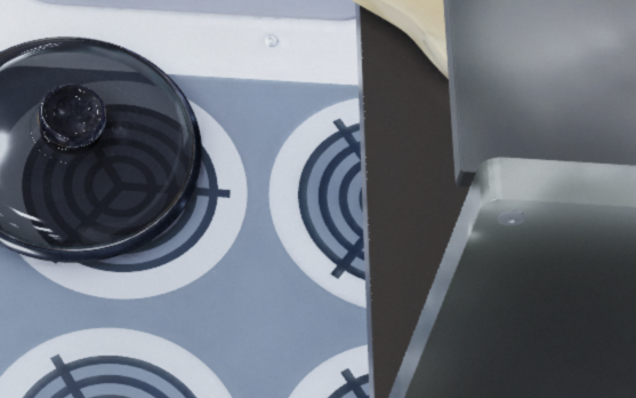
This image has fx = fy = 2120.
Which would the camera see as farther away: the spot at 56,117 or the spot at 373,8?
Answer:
The spot at 56,117, I'd say.
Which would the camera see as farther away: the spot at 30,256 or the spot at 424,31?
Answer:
The spot at 30,256, I'd say.
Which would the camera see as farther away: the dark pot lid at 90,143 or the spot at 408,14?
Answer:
The dark pot lid at 90,143, I'd say.
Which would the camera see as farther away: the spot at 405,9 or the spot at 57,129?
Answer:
The spot at 57,129, I'd say.
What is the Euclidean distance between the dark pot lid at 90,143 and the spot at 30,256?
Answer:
That's roughly 6.0cm.
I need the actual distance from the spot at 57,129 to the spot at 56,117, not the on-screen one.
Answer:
Somewhere around 0.7cm.
